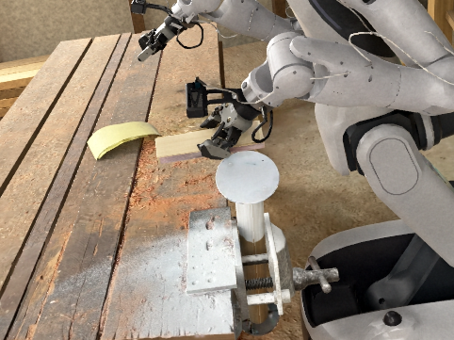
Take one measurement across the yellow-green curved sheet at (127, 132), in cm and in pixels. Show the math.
Actual size: about 19.6 cm
Opposite edges: (89, 147), (151, 124)
Apparent size = sqrt((151 - 89)^2 + (147 - 124)^2) = 66 px
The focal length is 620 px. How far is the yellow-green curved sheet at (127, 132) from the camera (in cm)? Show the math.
Distance = focal length * actual size / apparent size = 620 * 19.6 / 66 = 184.1 cm
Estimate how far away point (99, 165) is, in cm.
172.4
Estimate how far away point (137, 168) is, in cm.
169.8
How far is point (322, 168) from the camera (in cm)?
308.8
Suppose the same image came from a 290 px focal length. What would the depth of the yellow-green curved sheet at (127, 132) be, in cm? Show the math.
Distance = focal length * actual size / apparent size = 290 * 19.6 / 66 = 86.1 cm
